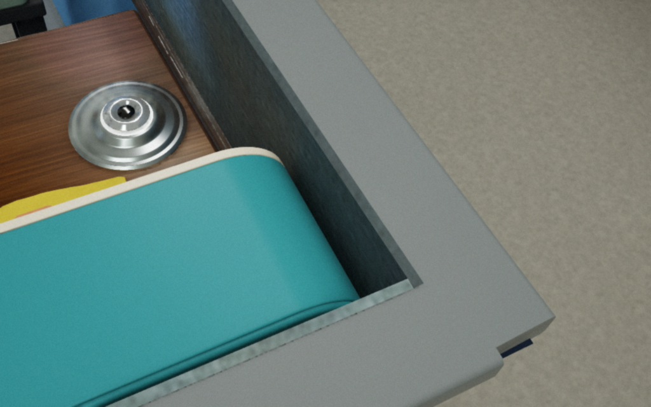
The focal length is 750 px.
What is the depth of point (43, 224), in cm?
37.1
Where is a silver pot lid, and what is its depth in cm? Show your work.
Location: (116, 135)
Edges: (68, 125), (186, 125)
Span in the image = 186 − 68 = 118 px
Actual span ≈ 9.1 cm
Distance = focal length × actual span ÷ span in the image = 750 × 9.1 ÷ 118 = 57.8 cm
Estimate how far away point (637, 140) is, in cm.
157.6
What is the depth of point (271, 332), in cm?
35.3
